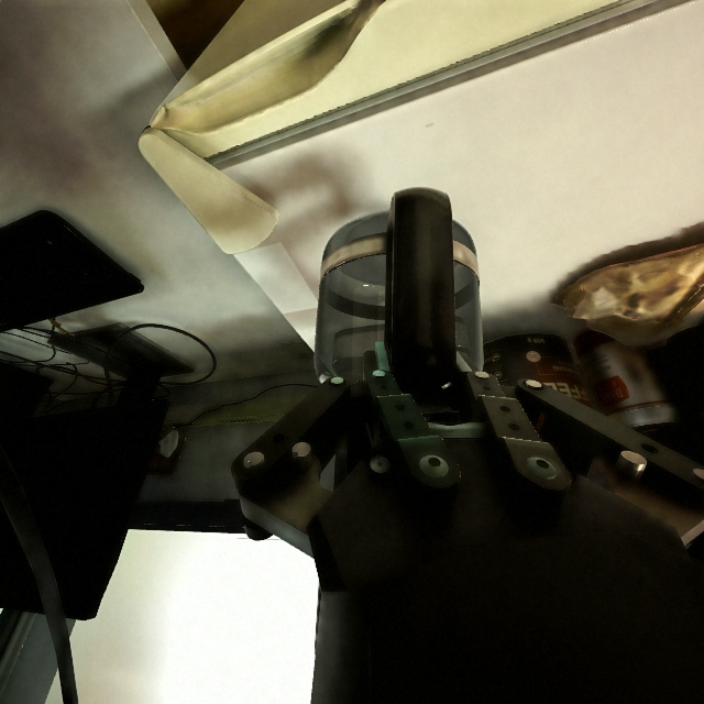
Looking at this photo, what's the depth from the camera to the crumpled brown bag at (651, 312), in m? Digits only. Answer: 0.289
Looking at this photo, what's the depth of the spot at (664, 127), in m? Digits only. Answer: 0.201
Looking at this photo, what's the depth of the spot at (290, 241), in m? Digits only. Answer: 0.293
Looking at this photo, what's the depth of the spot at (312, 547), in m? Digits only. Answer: 0.064
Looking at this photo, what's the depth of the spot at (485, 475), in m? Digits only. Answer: 0.075
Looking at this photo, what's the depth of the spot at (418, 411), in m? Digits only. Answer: 0.089
